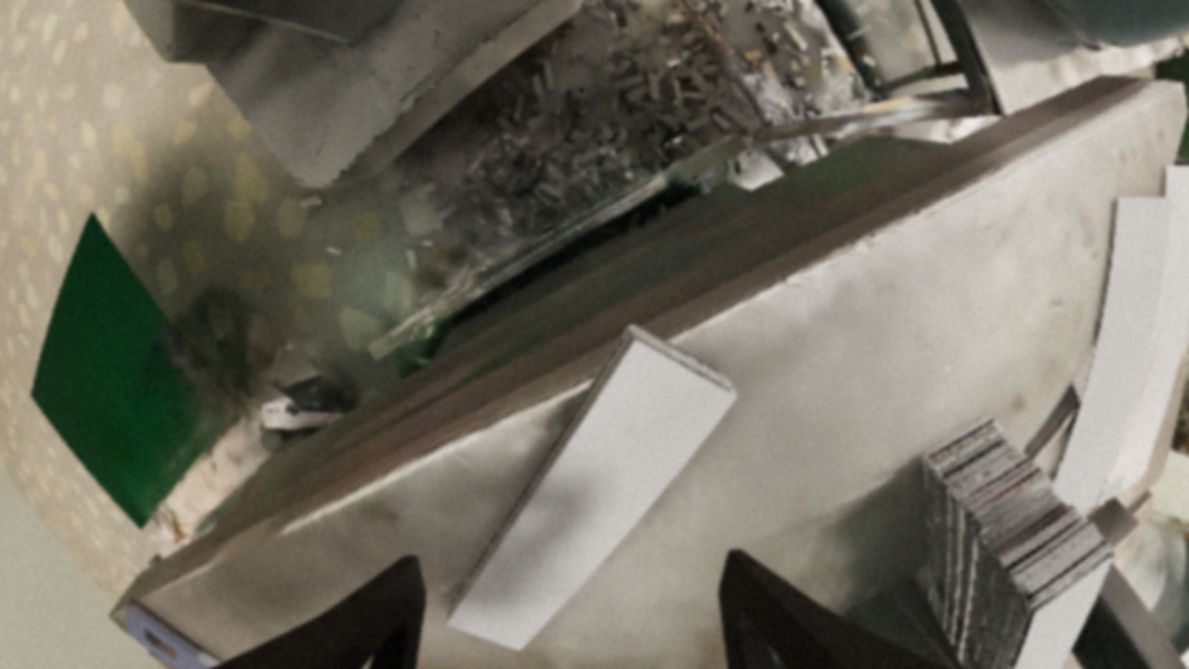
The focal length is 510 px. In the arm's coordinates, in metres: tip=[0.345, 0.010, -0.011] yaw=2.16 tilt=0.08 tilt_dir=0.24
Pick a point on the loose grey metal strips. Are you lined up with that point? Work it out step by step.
Loose grey metal strips: at (1122, 477)
Where the gripper would land: (577, 444)
Gap right in the picture ≈ 0.334 m
Gap up in the picture ≈ -0.042 m
Picture right, in the arm's axes = (cos(yaw), sin(yaw)) = (cos(2.16), sin(2.16)) = (-0.556, 0.831)
Picture up, in the arm's axes = (-sin(yaw), cos(yaw)) = (-0.831, -0.556)
Move = gap right × picture right + gap up × picture up = 0.334 × (-0.556, 0.831) + (-0.042) × (-0.831, -0.556) = (-0.151, 0.301) m
Target = tip + move = (0.345, 0.010) + (-0.151, 0.301) = (0.194, 0.311) m
Length of the move = √((-0.151)² + 0.301²) = 0.337 m
Lined up (within 0.02 m)? 0.337 ≥ 0.02, so no
